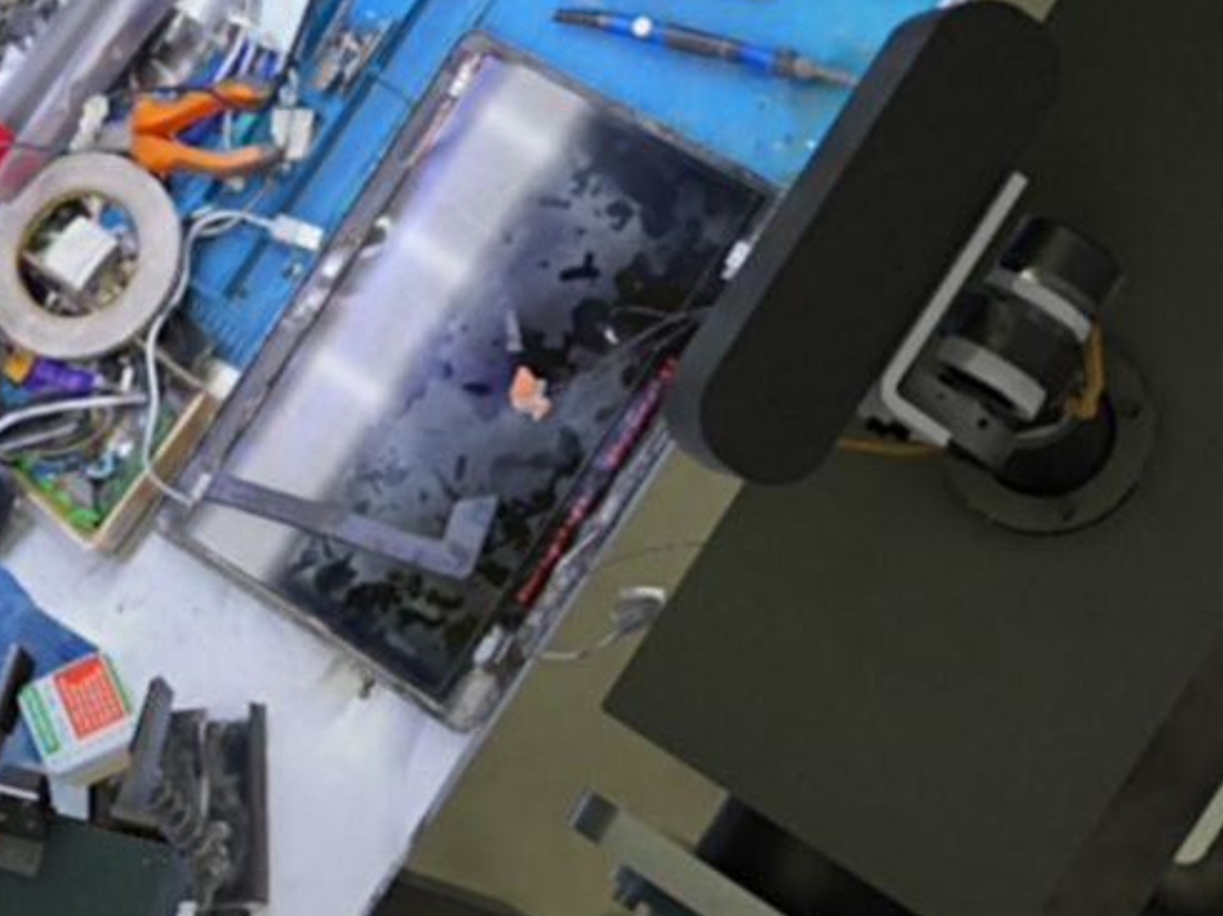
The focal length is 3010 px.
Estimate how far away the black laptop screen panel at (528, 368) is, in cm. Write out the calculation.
Physical size ≈ 34.6 cm
Edge pixels: (342, 659), (680, 132)
Apparent size = √((680 − 342)² + (659 − 132)²) = 626 px
Depth = focal length × physical size / apparent size = 3010 × 34.6 / 626 = 166.4 cm
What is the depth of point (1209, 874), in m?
1.51
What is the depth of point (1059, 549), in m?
0.99
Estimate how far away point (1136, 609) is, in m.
0.97
